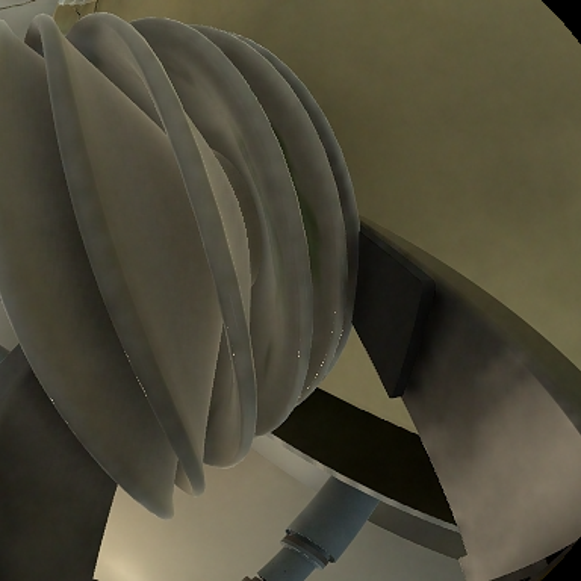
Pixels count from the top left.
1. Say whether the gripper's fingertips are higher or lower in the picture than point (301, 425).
higher
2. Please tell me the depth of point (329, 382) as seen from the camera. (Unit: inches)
8.1
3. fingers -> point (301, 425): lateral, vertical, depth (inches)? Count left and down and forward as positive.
-3.1, +14.8, +7.9
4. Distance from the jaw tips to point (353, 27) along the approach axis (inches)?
2.1
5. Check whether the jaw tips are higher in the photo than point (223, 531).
yes
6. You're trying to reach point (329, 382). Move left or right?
right
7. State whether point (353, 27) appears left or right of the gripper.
right
